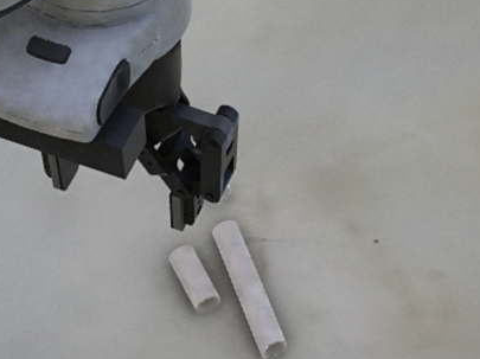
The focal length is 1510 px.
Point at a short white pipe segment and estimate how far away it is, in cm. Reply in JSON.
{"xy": [202, 287], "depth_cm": 107.4}
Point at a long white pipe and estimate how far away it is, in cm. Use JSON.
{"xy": [250, 293], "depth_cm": 107.0}
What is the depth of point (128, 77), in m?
0.723
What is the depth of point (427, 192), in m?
1.149
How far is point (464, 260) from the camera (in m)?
1.113
